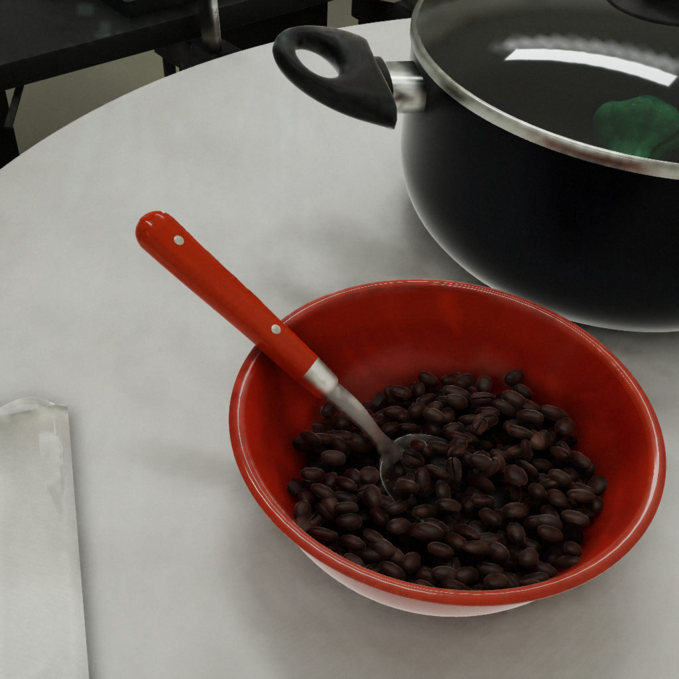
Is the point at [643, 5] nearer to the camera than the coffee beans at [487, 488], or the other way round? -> the coffee beans at [487, 488]
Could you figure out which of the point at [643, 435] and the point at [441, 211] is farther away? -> the point at [441, 211]
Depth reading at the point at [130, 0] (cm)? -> 68.4cm
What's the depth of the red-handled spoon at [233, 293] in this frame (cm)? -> 35.7cm
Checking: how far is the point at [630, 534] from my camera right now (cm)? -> 31.1cm
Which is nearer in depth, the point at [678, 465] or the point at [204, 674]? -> the point at [204, 674]
